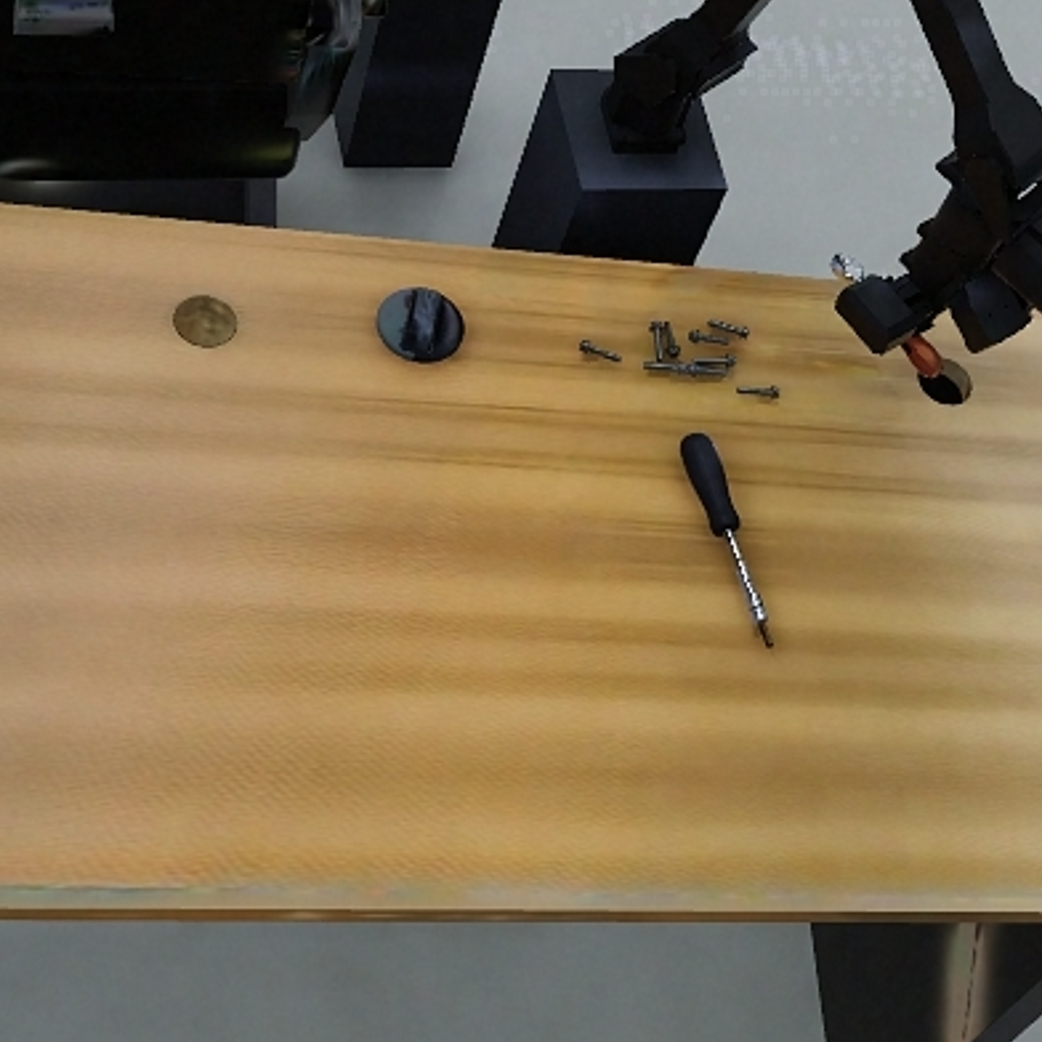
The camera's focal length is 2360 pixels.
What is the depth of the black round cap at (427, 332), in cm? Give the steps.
True size ≈ 7.3 cm
Edges: (389, 295), (450, 355)
Size in the image = √((450 − 389)² + (355 − 295)²) = 86 px
Depth = focal length × true size / size in the image = 2360 × 7.3 / 86 = 200.3 cm
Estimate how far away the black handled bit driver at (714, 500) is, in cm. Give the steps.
True size ≈ 17.2 cm
Edges: (692, 433), (756, 624)
Size in the image = √((756 − 692)² + (624 − 433)²) = 201 px
Depth = focal length × true size / size in the image = 2360 × 17.2 / 201 = 202.0 cm
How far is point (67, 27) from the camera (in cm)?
210.0
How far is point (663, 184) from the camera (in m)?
2.13
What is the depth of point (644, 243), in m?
2.19
